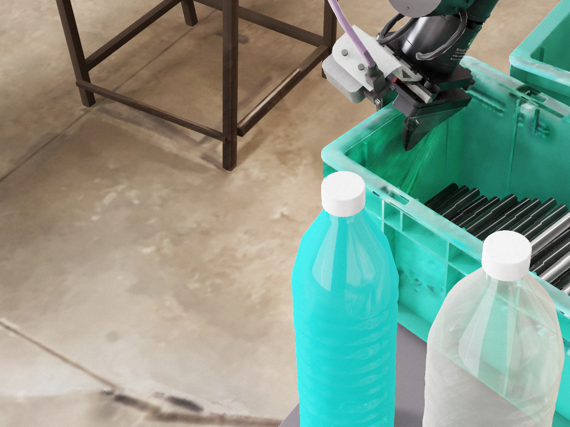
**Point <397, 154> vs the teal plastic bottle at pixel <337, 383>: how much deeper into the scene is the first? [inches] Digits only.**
9

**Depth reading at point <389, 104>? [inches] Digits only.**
42

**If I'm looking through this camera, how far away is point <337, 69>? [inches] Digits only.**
37

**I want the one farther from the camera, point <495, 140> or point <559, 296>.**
point <495, 140>

